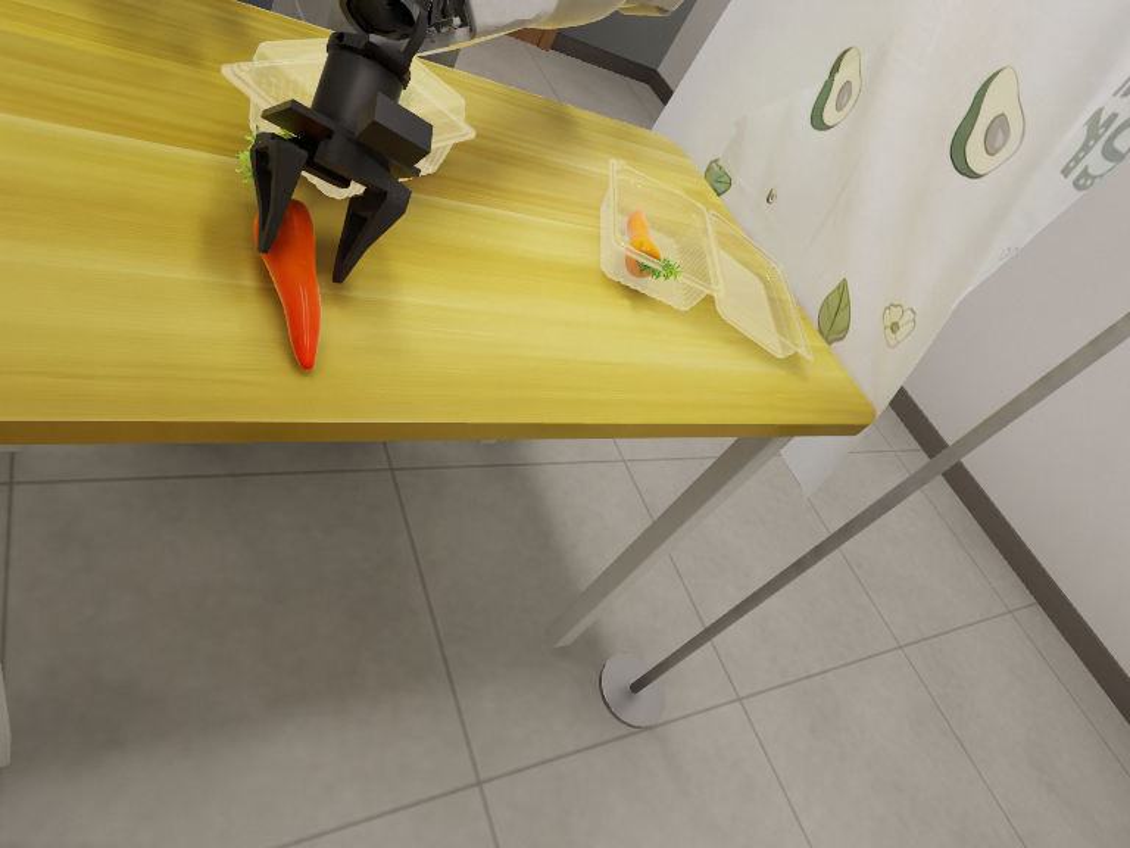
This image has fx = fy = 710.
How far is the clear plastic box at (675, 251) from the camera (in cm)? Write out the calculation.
Physical span ≈ 28.6 cm
Opposite edges: (600, 211), (800, 318)
Span in pixels = √((800 − 600)² + (318 − 211)²) = 227 px
Depth = focal length × physical span ÷ span in pixels = 710 × 28.6 ÷ 227 = 89.5 cm
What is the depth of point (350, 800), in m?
1.022
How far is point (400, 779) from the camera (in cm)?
107.0
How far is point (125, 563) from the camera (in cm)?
108.3
